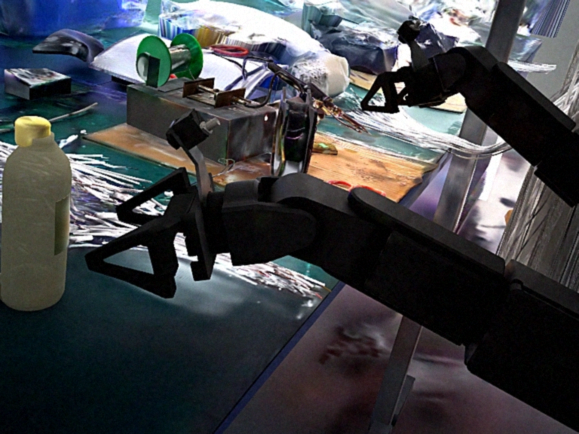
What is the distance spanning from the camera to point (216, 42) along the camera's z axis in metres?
1.52

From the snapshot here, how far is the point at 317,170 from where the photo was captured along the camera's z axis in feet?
3.66

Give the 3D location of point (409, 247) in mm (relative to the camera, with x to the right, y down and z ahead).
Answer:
(102, 26, 593)

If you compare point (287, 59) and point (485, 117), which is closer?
point (485, 117)

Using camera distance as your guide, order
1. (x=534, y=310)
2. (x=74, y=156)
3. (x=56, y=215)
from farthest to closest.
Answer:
(x=74, y=156) → (x=56, y=215) → (x=534, y=310)

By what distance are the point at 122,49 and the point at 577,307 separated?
1.07m

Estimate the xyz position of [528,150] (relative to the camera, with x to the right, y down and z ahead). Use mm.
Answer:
(358, -100, 1041)

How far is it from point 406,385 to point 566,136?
100.3cm

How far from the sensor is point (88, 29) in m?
1.69

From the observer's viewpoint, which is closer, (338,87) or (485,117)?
(485,117)

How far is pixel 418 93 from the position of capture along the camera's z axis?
112.4 centimetres

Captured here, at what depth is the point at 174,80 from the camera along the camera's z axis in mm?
1160

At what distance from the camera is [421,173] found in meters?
1.19

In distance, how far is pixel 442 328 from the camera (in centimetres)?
60.4

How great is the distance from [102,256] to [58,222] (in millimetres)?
69

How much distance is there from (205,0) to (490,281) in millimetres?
1224

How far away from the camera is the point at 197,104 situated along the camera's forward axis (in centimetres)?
109.4
